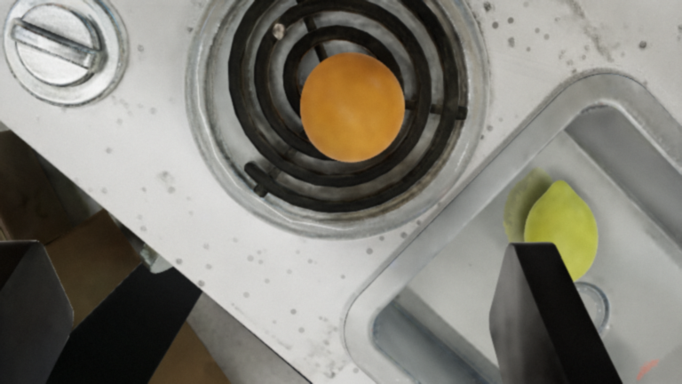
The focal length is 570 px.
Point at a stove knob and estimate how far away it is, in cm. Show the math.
Pixel: (69, 37)
Opposite edges: (23, 65), (93, 25)
Size in pixels = sqrt((93 - 23)**2 + (65 - 25)**2) = 81 px
Physical size ~ 3.4 cm
Depth = focal length * physical size / size in pixels = 570 * 3.4 / 81 = 23.9 cm
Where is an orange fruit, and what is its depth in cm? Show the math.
Pixel: (341, 98)
Opposite edges: (352, 52), (352, 161)
Size in pixels = 161 - 52 = 109 px
Physical size ~ 4.1 cm
Depth = focal length * physical size / size in pixels = 570 * 4.1 / 109 = 21.4 cm
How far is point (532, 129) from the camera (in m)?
0.26
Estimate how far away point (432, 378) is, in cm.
30.0
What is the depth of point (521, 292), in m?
0.09
